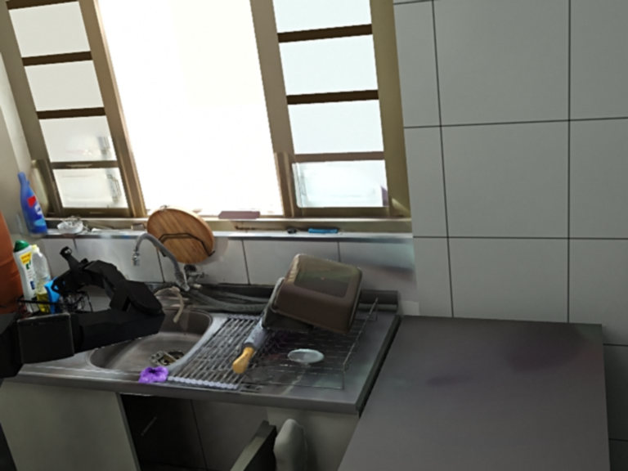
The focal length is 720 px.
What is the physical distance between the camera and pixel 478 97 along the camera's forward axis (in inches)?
75.62

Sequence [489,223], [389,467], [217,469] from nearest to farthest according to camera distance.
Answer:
[389,467] → [489,223] → [217,469]

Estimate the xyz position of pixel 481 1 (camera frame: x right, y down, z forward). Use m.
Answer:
(0.425, -0.596, 1.823)

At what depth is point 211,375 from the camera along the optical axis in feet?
6.571

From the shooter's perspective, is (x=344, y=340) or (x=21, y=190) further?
(x=21, y=190)

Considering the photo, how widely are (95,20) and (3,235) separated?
776mm

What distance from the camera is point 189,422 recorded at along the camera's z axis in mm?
2755

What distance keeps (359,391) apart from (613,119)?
0.954m

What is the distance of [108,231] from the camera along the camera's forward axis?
2.543 metres

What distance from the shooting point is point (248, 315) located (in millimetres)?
2331

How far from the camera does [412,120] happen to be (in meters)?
2.004

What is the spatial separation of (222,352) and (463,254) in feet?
2.522

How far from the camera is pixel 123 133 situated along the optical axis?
2417 mm

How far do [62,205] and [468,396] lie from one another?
162.5 centimetres

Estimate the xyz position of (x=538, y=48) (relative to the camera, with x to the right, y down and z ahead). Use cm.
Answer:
(57.1, -47.5, 182.5)

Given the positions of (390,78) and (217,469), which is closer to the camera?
(390,78)

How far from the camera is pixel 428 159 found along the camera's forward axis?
2035 mm
